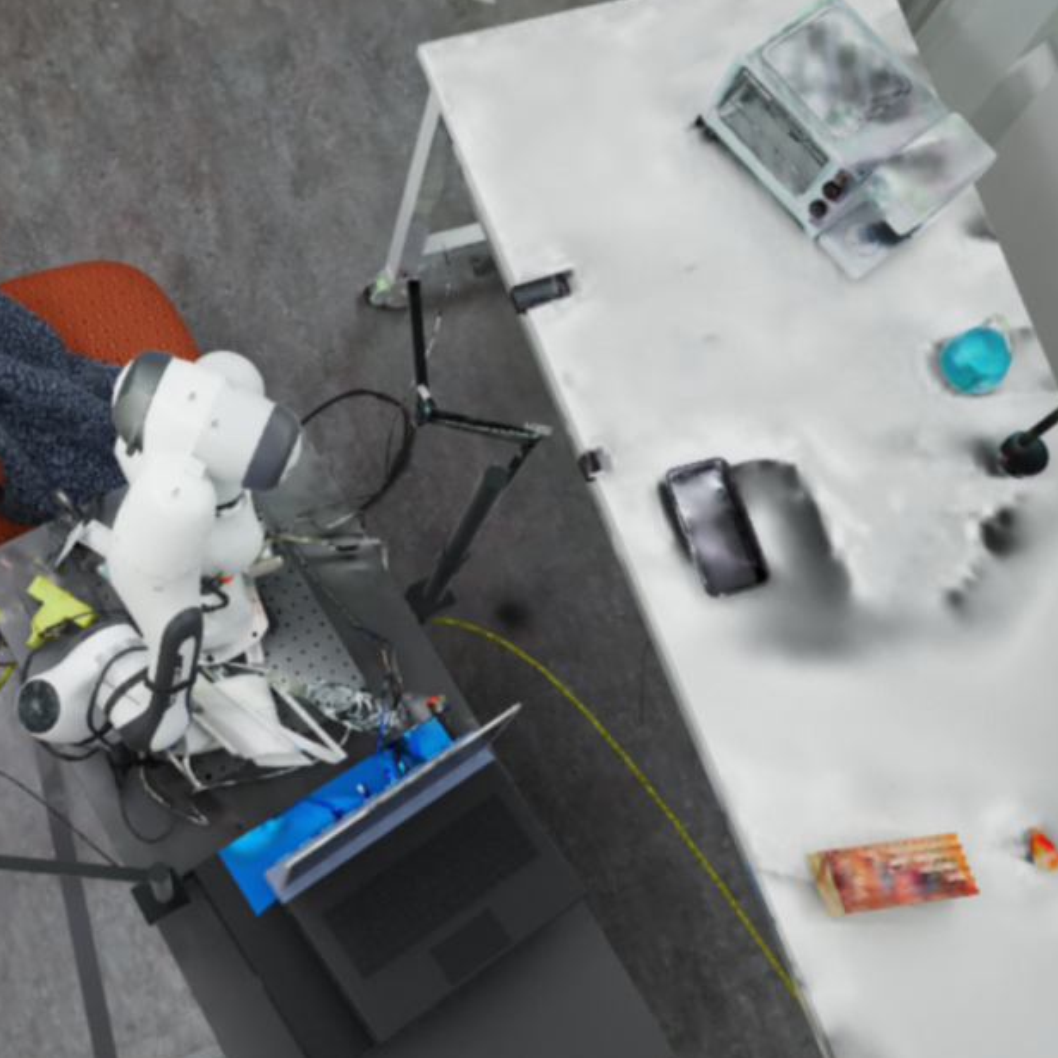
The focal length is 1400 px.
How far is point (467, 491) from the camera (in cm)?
317.4
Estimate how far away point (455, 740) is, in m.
2.148
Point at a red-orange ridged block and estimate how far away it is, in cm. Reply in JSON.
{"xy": [912, 878], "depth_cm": 215.8}
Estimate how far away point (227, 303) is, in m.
3.225
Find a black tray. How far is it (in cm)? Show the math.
Pixel: (733, 568)
Opposite edges: (694, 462), (741, 591)
Apparent span = sqrt((741 - 694)^2 + (591 - 462)^2) = 137 px
Physical span ≈ 23.2 cm
Distance = focal length * physical span / apparent span = 1400 * 23.2 / 137 = 237.1 cm
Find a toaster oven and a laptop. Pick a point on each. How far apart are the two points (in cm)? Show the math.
Toaster oven: at (852, 109), depth ≈ 238.8 cm
Laptop: at (403, 919), depth ≈ 203.1 cm
Gap across the image ≈ 152.5 cm
Depth gap = 238.8 - 203.1 = 35.7 cm
Total distance = sqrt(gap across the image^2 + depth gap^2) = sqrt(152.5^2 + 35.7^2) = 156.6 cm
